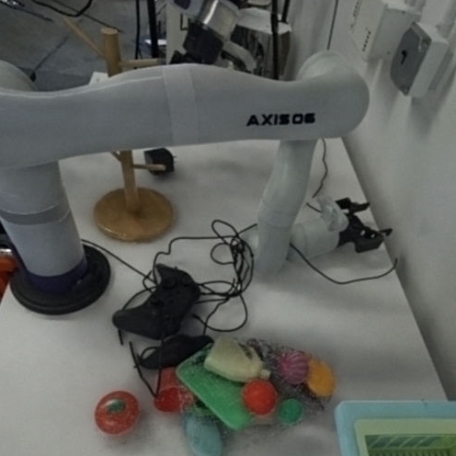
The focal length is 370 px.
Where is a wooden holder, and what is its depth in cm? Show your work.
Location: (129, 210)
Opposite edges: (111, 191), (174, 210)
Size in the image = sqrt((174 - 111)^2 + (210 - 191)^2) = 66 px
Real size: about 14.4 cm
Depth = focal length * real size / size in the image = 370 * 14.4 / 66 = 80.7 cm
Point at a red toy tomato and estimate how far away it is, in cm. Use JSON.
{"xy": [122, 395], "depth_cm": 50.6}
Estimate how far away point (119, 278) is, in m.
0.682
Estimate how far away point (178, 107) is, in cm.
42.5
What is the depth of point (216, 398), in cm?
49.8
